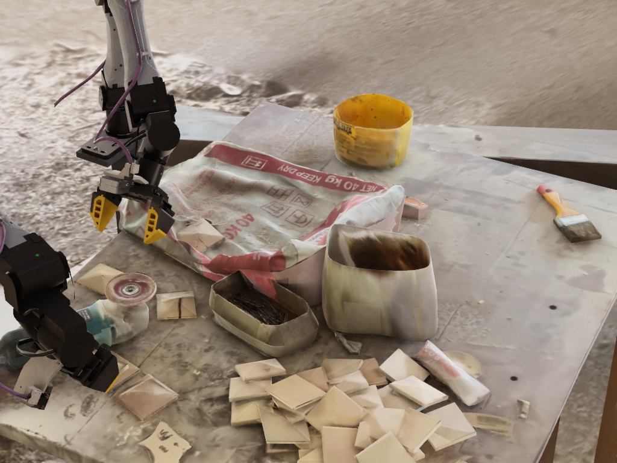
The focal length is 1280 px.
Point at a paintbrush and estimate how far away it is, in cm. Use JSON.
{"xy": [563, 220], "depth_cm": 244.2}
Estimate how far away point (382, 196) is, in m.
2.350
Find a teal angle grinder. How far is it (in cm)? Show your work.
Pixel: (128, 294)
Opposite edges: (106, 284), (139, 333)
Size in pixels = sqrt((139 - 106)**2 + (333 - 284)**2) = 59 px
Actual size ~ 9.8 cm
Distance from the camera = focal length * actual size / size in pixels = 1280 * 9.8 / 59 = 212.6 cm
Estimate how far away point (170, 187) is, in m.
2.459
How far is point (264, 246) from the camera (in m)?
2.378
